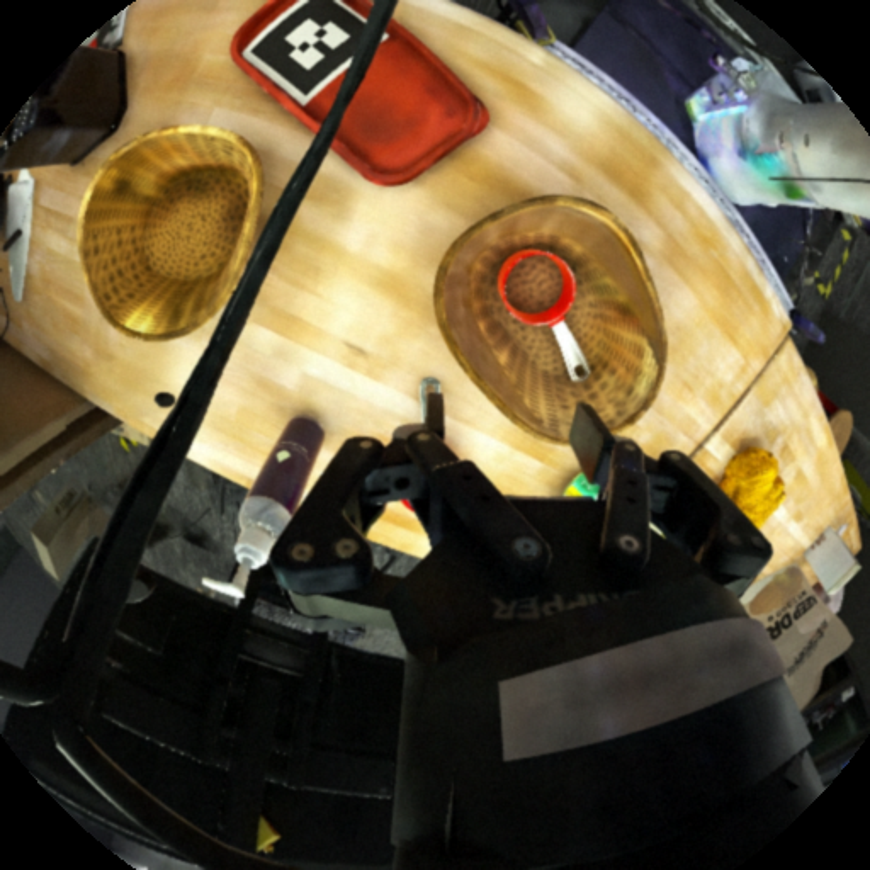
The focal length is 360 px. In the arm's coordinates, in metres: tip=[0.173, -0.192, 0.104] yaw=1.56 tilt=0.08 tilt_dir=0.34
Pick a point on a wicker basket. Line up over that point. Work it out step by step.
Wicker basket: pixel (163, 206)
Where the gripper would land: (476, 318)
Gap right in the picture ≈ -0.304 m
Gap up in the picture ≈ 0.127 m
Picture right, in the arm's axes = (cos(yaw), sin(yaw)) = (cos(1.56), sin(1.56)) = (0.011, 1.000)
Picture up, in the arm's axes = (-sin(yaw), cos(yaw)) = (-1.000, 0.011)
Move = gap right × picture right + gap up × picture up = -0.304 × (0.011, 1.000) + 0.127 × (-1.000, 0.011) = (-0.130, -0.303) m
New position = tip + move = (0.173, -0.192) + (-0.130, -0.303) = (0.043, -0.495) m
Distance to move = √((-0.130)² + (-0.303)²) = 0.330 m
Lined up already (within 0.02 m)? 0.330 ≥ 0.02, so no
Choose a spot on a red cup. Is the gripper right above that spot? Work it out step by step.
Red cup: pixel (566, 347)
Where the gripper would land: (476, 318)
Gap right in the picture ≈ 0.081 m
Gap up in the picture ≈ -0.017 m
Picture right, in the arm's axes = (cos(yaw), sin(yaw)) = (cos(1.56), sin(1.56)) = (0.011, 1.000)
Picture up, in the arm's axes = (-sin(yaw), cos(yaw)) = (-1.000, 0.011)
Move = gap right × picture right + gap up × picture up = 0.081 × (0.011, 1.000) + (-0.017) × (-1.000, 0.011) = (0.018, 0.081) m
New position = tip + move = (0.173, -0.192) + (0.018, 0.081) = (0.191, -0.111) m
Distance to move = √(0.018² + 0.081²) = 0.083 m
Lined up (within 0.02 m)? 0.083 ≥ 0.02, so no
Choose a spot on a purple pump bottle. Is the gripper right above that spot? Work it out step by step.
Purple pump bottle: pixel (301, 434)
Where the gripper would land: (476, 318)
Gap right in the picture ≈ -0.165 m
Gap up in the picture ≈ -0.117 m
Picture right, in the arm's axes = (cos(yaw), sin(yaw)) = (cos(1.56), sin(1.56)) = (0.011, 1.000)
Picture up, in the arm's axes = (-sin(yaw), cos(yaw)) = (-1.000, 0.011)
Move = gap right × picture right + gap up × picture up = -0.165 × (0.011, 1.000) + (-0.117) × (-1.000, 0.011) = (0.115, -0.166) m
New position = tip + move = (0.173, -0.192) + (0.115, -0.166) = (0.288, -0.358) m
Distance to move = √(0.115² + (-0.166)²) = 0.202 m
Lined up (within 0.02 m)? 0.202 ≥ 0.02, so no
